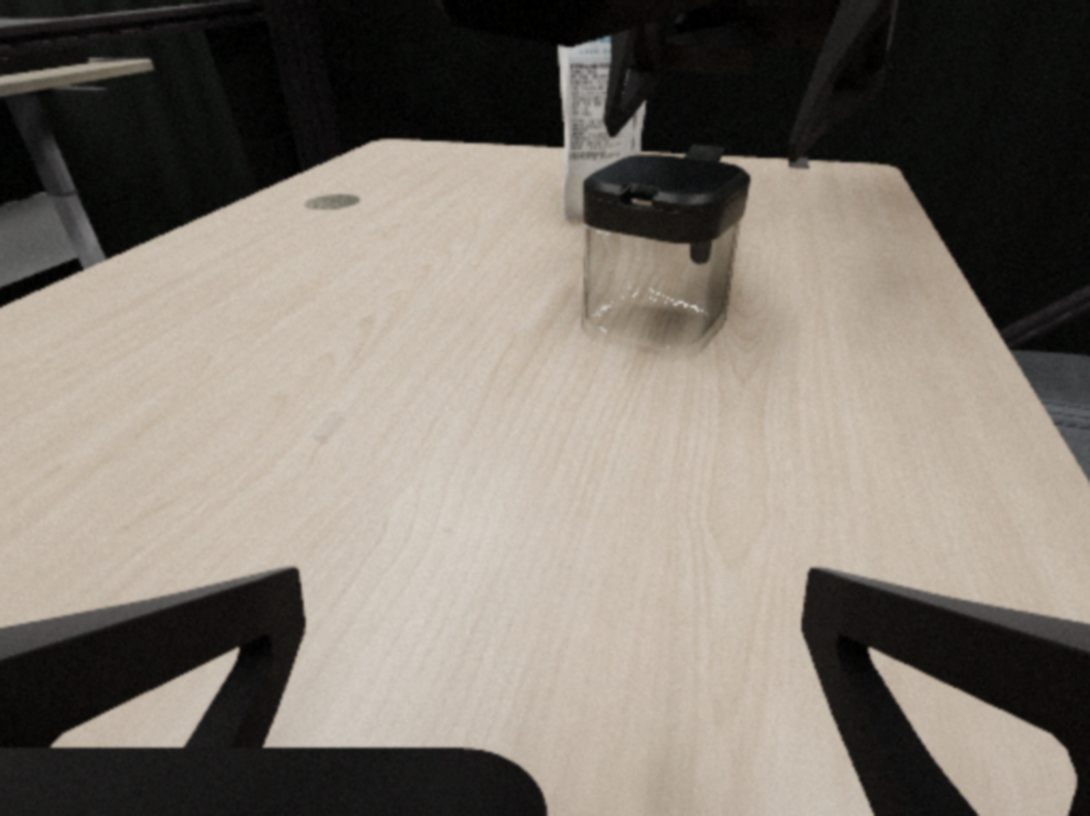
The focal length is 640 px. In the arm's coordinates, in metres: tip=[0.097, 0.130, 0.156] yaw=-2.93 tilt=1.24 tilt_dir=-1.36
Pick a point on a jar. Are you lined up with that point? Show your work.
Jar: at (629, 212)
Spot straight below the gripper: (556, 776)
Offset right in the image: about 0.038 m
Offset up in the image: about 0.224 m
Image right, in the arm's axes = (cos(yaw), sin(yaw)) = (cos(-2.93), sin(-2.93)) = (-0.978, -0.210)
Image up, in the arm's axes = (-sin(yaw), cos(yaw)) = (0.210, -0.978)
Move = offset right * image right + offset up * image up = 0.038 * (-0.978, -0.210) + 0.224 * (0.210, -0.978) = (0.010, -0.227) m
Target = tip + move = (0.097, 0.130) + (0.010, -0.227) = (0.107, -0.097) m
Distance to move = sqrt(0.010^2 + (-0.227)^2) = 0.227 m
Lined up (within 0.02 m)? 0.227 >= 0.02, so no
